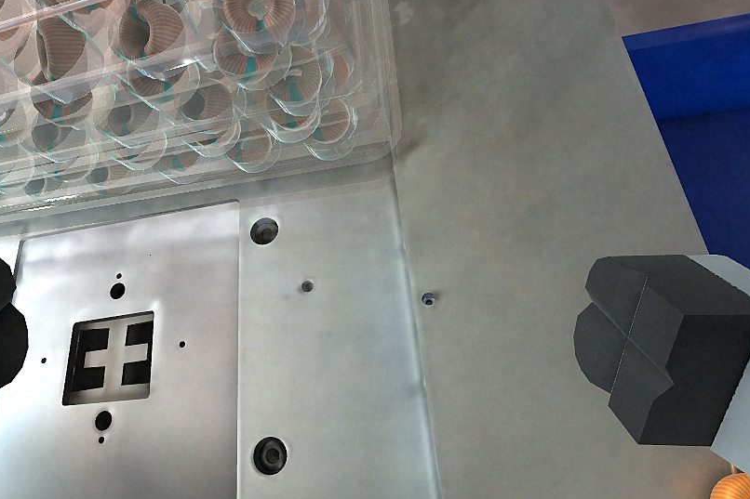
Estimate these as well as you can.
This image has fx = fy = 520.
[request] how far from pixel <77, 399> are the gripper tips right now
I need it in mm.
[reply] 223
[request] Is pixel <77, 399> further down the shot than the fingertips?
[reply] yes
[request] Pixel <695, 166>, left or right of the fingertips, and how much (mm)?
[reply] right by 268
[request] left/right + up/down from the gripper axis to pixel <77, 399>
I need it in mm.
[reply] left by 112 / down by 136
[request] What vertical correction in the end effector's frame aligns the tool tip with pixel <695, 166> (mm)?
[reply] down by 60
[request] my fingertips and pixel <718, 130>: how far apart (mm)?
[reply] 416
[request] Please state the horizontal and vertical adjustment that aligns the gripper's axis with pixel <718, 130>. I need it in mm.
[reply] right by 288 / down by 38
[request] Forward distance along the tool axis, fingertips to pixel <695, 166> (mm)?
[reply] 282
